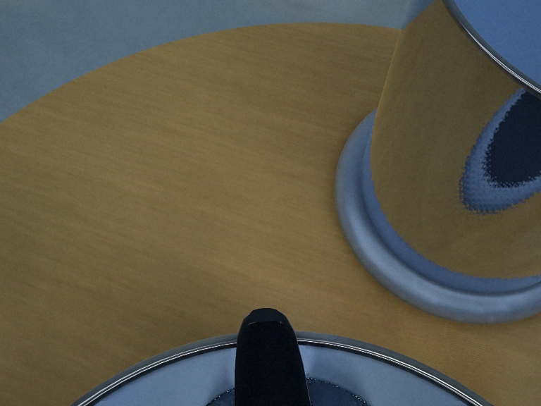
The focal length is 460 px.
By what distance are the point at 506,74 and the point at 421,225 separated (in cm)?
10.1

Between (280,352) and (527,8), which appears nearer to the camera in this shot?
(280,352)

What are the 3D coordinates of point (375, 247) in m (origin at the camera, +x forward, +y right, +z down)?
(0.257, 0.058, 0.025)

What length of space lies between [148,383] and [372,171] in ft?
0.533

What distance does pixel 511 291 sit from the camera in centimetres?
24.3

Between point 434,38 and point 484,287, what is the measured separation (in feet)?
0.479

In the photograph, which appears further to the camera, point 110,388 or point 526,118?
point 526,118

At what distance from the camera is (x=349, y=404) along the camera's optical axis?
0.692ft

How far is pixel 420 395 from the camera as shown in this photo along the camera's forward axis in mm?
107

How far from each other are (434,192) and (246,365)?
133 millimetres

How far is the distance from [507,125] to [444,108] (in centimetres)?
2.2

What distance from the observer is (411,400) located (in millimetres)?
123

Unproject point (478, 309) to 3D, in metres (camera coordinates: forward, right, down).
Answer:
(0.243, 0.110, 0.056)

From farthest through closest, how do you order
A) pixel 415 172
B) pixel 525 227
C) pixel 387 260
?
1. pixel 387 260
2. pixel 415 172
3. pixel 525 227

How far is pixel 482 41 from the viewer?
0.116 m

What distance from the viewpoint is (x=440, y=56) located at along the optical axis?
13.5 cm

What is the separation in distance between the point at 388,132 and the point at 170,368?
0.138 meters

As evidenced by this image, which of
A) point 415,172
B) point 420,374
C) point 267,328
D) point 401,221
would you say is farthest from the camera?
point 401,221

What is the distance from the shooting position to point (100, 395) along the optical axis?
88 millimetres

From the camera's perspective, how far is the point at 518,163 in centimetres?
13.5

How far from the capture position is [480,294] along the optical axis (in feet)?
0.797

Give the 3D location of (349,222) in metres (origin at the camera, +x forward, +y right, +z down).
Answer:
(0.266, 0.046, 0.011)
